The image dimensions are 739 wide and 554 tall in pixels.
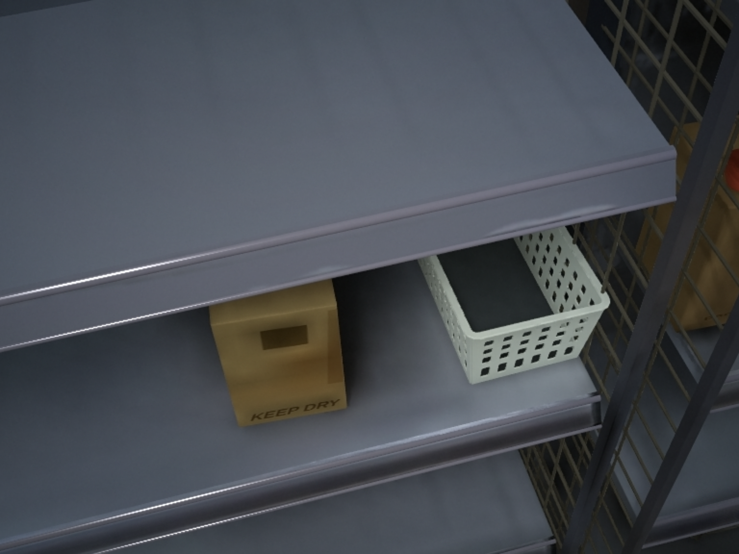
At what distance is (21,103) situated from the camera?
24.18 inches

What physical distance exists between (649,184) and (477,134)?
113 millimetres

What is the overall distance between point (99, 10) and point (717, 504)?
842 millimetres

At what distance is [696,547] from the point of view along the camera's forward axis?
125.2cm

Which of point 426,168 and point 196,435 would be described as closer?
point 426,168

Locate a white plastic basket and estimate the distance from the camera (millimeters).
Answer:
(516, 312), 833 millimeters

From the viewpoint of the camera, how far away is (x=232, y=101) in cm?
60.6

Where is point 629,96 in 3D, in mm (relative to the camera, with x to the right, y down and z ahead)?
(174, -121, 592)

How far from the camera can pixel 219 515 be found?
29.07 inches

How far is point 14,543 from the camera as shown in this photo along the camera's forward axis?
2.316 feet

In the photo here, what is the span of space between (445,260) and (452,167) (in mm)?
328

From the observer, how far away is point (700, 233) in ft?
2.283

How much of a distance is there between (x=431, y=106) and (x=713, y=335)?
1.260 feet

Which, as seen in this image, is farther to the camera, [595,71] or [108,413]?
[108,413]

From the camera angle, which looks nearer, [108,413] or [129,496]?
[129,496]

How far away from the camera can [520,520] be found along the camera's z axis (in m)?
1.026

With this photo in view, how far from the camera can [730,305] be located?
2.593 ft

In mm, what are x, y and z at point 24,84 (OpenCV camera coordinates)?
(-248, -139, 628)
